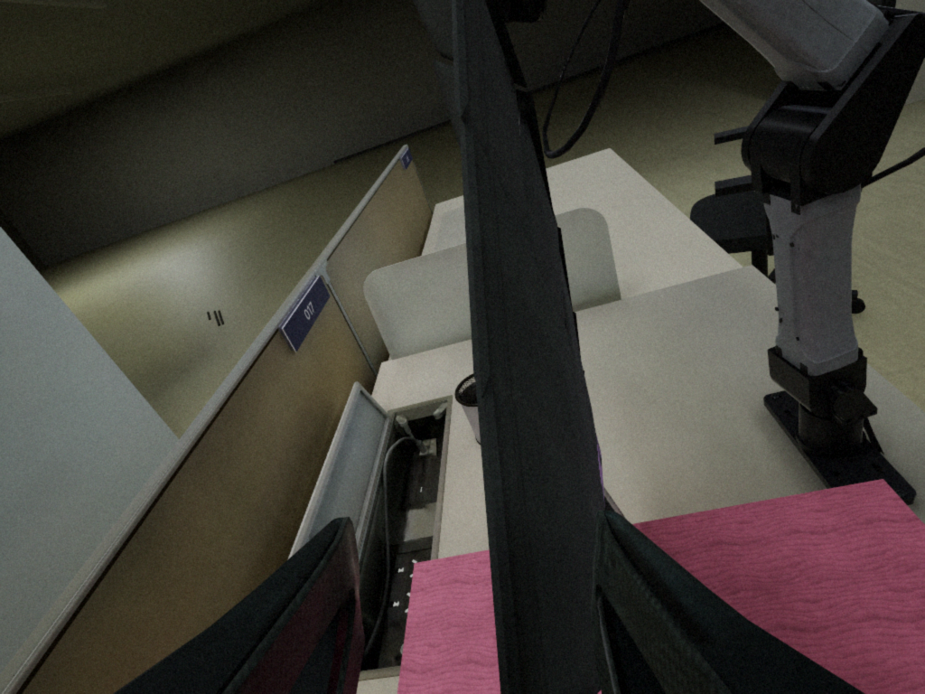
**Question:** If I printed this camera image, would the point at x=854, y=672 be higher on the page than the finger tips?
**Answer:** No.

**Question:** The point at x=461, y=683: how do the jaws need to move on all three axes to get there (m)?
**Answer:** Estimate: 0.003m to the left, 0.369m down and 0.212m forward.

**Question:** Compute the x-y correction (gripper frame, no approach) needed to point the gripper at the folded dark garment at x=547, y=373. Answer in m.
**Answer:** The sideways and vertical offset from the gripper's axis to the folded dark garment at x=547, y=373 is 0.030m to the right and 0.013m down.

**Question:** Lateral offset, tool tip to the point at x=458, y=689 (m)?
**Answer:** For the point at x=458, y=689: 0.005m to the left.

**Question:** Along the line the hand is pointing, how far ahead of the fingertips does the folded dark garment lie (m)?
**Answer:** Still 0.098m.

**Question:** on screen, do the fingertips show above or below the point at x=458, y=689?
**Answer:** In the image, the fingertips are above the point at x=458, y=689.

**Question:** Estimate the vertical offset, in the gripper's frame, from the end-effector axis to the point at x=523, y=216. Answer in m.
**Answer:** The gripper's vertical error to the point at x=523, y=216, expressed in its own frame, is 0.038m up.

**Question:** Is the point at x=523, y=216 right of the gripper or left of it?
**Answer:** Right, I think.

